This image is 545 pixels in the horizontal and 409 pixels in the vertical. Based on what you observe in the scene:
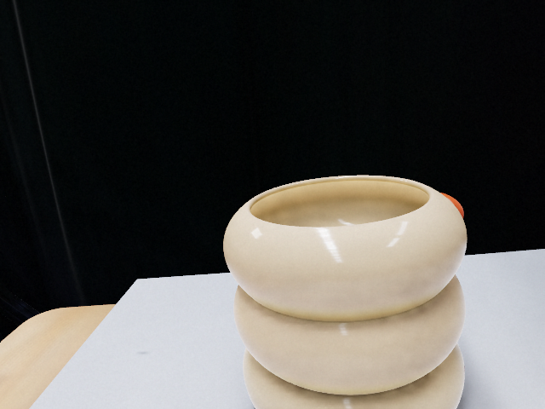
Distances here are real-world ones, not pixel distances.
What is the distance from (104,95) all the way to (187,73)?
237 mm

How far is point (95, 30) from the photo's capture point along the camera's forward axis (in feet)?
3.541

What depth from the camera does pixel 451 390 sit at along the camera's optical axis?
16.8 cm

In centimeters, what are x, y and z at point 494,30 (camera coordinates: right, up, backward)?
(57.7, 45.3, -108.8)

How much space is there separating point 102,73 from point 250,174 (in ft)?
1.544

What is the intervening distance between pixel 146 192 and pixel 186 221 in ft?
0.446

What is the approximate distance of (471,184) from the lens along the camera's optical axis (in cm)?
119.4

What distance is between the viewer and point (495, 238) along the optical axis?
1240 mm

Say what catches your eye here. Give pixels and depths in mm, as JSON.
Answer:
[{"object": "cream pen holder cup", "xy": [347, 315], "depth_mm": 146}]

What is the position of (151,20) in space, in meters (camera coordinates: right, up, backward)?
(-0.300, 0.456, -1.034)

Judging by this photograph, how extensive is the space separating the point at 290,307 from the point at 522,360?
0.145 m

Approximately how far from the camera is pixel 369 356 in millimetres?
146

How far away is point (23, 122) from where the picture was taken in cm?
124.5

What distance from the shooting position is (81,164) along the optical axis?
3.882 ft

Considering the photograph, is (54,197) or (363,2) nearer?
(363,2)

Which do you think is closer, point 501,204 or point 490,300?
point 490,300

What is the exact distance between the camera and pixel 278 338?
0.516 feet

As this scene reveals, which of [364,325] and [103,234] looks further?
[103,234]
